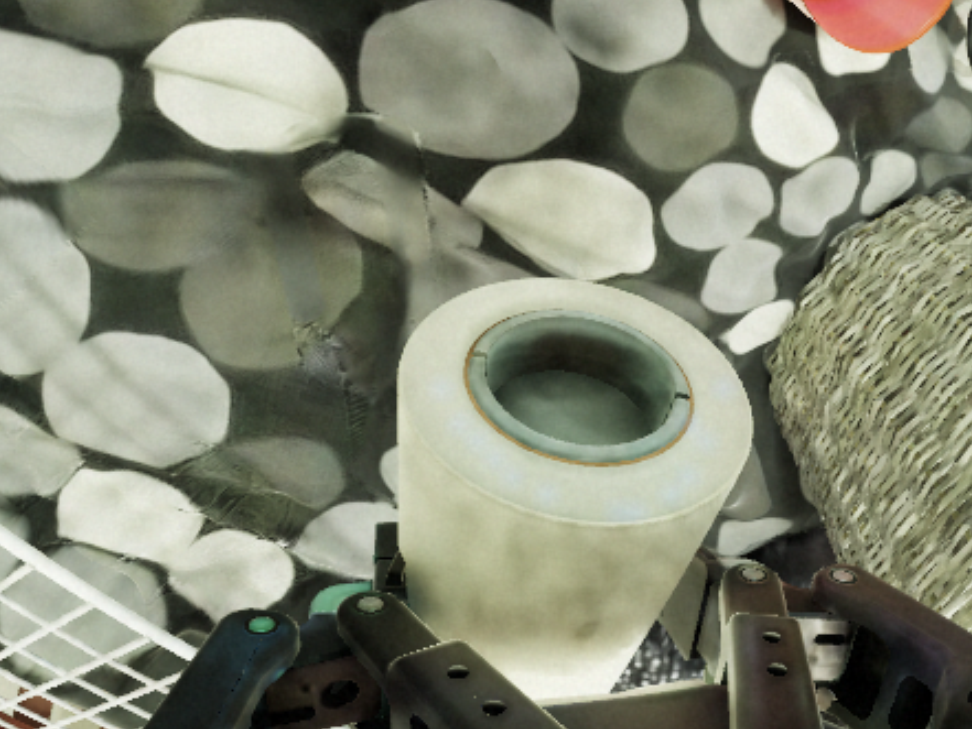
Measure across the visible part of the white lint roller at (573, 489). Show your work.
Actual size ≈ 5.5 cm
Edges: (396, 388), (692, 557)
Size in pixels = √((692 − 396)² + (557 − 388)²) = 341 px
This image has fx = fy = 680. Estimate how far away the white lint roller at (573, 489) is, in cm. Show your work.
Depth = focal length × actual size / size in pixels = 680 × 5.5 / 341 = 11.0 cm
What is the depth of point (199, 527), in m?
0.421
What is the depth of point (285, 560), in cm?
46.3
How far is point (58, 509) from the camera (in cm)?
38.4
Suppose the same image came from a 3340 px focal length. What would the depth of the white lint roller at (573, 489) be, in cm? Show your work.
Depth = focal length × actual size / size in pixels = 3340 × 5.5 / 341 = 53.9 cm
